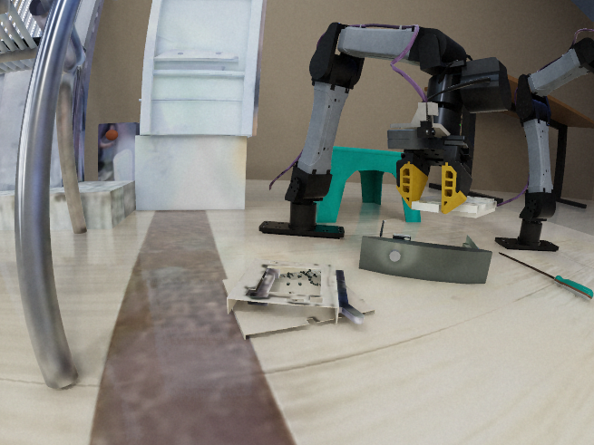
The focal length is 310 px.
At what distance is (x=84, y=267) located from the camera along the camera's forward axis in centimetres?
44.5

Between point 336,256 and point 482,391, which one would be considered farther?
point 336,256

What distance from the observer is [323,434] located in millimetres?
194

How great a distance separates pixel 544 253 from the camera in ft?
2.094

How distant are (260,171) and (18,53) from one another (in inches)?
62.61

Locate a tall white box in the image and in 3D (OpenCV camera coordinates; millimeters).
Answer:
(187, 67), at (-329, -457, 810)

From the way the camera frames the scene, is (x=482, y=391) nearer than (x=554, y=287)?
Yes

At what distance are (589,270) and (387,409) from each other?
68.5 cm

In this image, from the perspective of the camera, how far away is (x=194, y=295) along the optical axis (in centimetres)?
40.2

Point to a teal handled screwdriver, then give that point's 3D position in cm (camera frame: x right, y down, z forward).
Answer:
(589,294), at (50.2, 12.6, 35.9)

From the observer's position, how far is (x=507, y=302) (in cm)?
39.6

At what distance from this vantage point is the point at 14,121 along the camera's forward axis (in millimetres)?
664

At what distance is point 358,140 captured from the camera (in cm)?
197.5

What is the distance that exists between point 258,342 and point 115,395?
156 mm

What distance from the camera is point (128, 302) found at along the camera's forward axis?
0.362 m

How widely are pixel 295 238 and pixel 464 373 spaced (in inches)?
19.19

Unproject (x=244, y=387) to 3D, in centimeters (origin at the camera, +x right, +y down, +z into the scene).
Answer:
(-4.6, 14.2, 24.2)

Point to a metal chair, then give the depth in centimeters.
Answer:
(53, 96), 22.2 centimeters

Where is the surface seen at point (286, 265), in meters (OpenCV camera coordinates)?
(-0.016, 0.063, 0.458)

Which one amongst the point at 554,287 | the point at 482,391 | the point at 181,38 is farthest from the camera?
the point at 181,38
